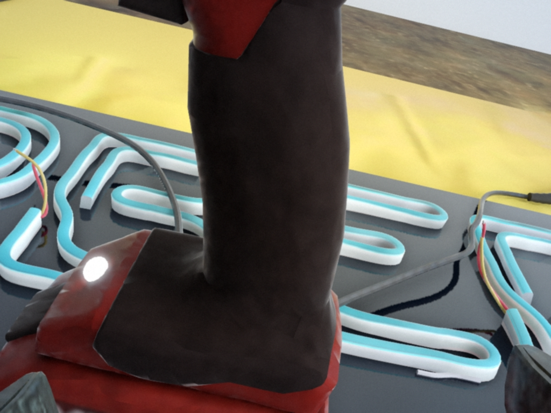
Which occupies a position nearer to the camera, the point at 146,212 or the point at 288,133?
the point at 288,133

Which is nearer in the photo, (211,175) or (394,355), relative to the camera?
(211,175)

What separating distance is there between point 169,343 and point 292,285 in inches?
1.45

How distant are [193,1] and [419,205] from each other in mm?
288

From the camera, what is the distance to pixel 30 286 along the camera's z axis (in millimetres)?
245

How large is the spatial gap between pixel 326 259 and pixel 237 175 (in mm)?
35

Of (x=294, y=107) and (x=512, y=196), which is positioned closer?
(x=294, y=107)

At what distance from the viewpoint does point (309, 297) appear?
156 mm

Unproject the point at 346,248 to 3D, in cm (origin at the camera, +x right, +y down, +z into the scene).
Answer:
(4.1, 2.4, 31.7)

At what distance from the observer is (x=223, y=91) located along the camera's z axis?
12.5 centimetres

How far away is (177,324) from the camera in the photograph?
154 millimetres

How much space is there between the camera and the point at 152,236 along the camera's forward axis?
7.31 inches

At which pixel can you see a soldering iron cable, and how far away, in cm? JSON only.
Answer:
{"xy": [390, 281], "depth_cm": 28.5}

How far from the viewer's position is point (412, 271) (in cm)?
29.5

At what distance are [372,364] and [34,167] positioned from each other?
19.9cm

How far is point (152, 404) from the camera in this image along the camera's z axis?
0.515ft

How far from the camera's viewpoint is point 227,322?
0.512ft

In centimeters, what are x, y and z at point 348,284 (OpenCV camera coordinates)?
(3.9, 4.2, 29.7)
